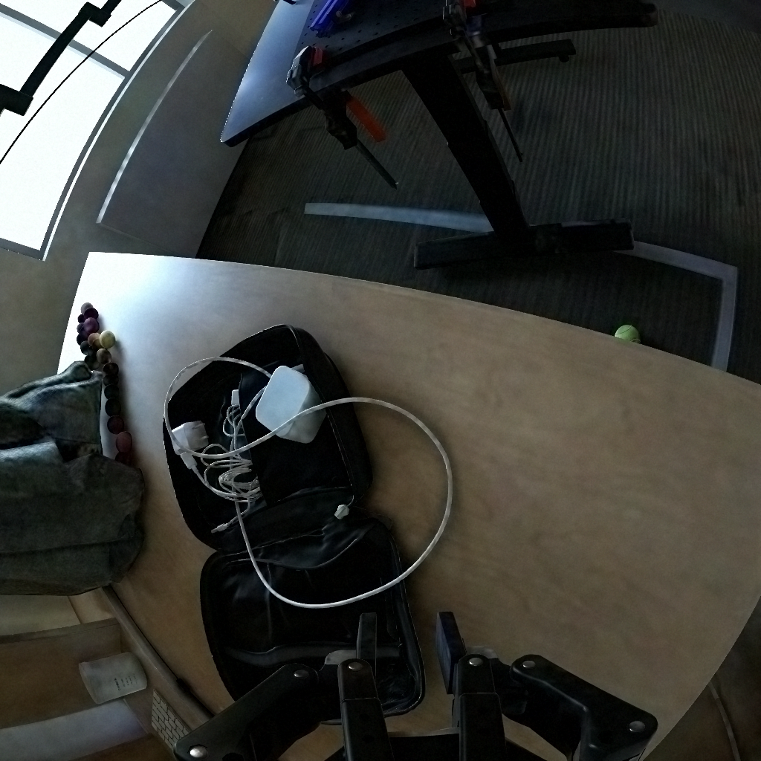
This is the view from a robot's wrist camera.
What up/down adjustment of the end effector, in its own frame, centers it on the white charging cable located at (187,455), in inches? Number only. Positive means down. -2.1
How far across, left or right, is the white charging cable located at (187,455) from the jaws, in inches? Number only. Use signs: + is right. -7.7
Which one is less far from the gripper tips: pixel (331,478) or the coiled white cable located at (253,484)? pixel (331,478)
Left or right: which way must the jaws travel to line up with pixel (320,635)? left
